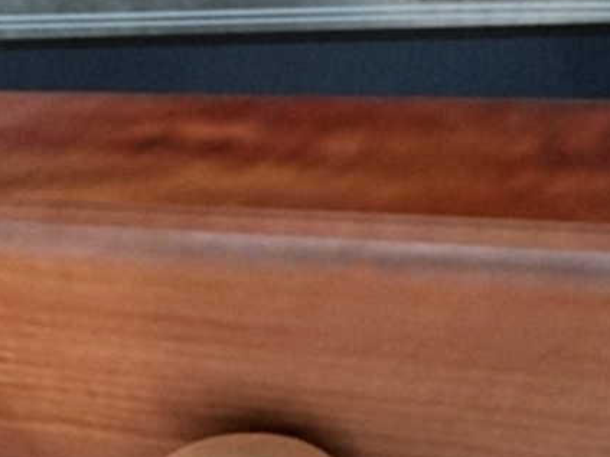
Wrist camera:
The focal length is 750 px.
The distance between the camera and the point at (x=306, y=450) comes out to 11.9 centimetres.
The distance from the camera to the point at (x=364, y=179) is 10.5 centimetres.
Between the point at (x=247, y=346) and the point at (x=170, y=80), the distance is 82.7 centimetres.
